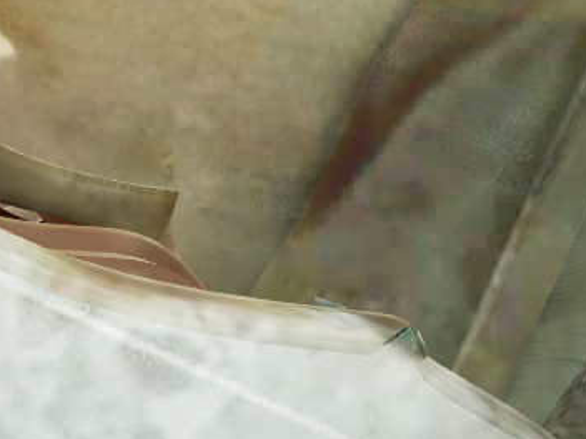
- camera-to-pixel (410, 93) distance (centimeters): 75.7
- farther of pixel (275, 356) and pixel (453, 40): pixel (453, 40)
- pixel (9, 65) camera range (centimeters): 71.9
